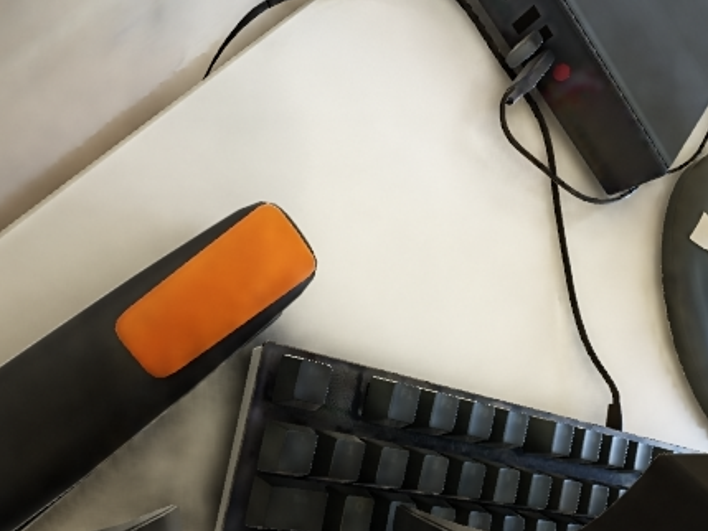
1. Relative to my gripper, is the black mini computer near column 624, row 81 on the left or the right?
Right!
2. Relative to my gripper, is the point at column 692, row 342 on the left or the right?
Right!
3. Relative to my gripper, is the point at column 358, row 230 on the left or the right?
Right!
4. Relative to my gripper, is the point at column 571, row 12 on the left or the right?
Right!
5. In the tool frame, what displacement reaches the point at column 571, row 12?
The gripper should go 0.150 metres right, 0.166 metres up and 0.178 metres forward.
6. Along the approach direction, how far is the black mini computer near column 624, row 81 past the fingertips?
The black mini computer near column 624, row 81 is 0.173 metres ahead.
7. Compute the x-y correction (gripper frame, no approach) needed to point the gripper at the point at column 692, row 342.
The alignment correction needed for the point at column 692, row 342 in the gripper's frame is 0.262 metres right and 0.013 metres down.
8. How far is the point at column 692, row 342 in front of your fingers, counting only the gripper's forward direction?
Roughly 0.141 metres ahead of the tips.
